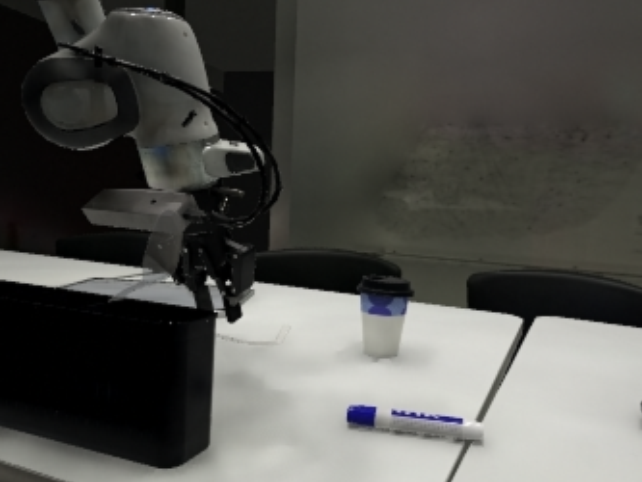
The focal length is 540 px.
From the viewpoint of this shot, is the paper coffee cup at <388, 334> under 160 centimeters away? Answer yes or no.
Answer: Yes.
Any idea how far the blue white marker at <392, 419> is from the black container at <89, 396>? Answer in cm. Round it. Leave out the unit.
Answer: 25
Is point <328, 471> or is the blue white marker at <392, 419> the farther one from the camera?
Answer: blue white marker at <392, 419>
How far does the paper coffee cup at <388, 334> sit from point <502, 344>? Answer in cm. Round it. Leave out the unit.
Answer: 24
what is distance of point <631, 365> to the camera
Answer in cm. Round it. Leave out the unit.
Answer: 76
Camera-wise, point <145, 450> or point <502, 344>, which is closer?
Answer: point <145, 450>
How far away from the viewer does the black container at <89, 396> sit? Answer in cm. Round it. Leave out the unit.
Answer: 43
Less than 20 centimeters from the camera: is that where point <432, 446> is? Answer yes or no.
Answer: No.
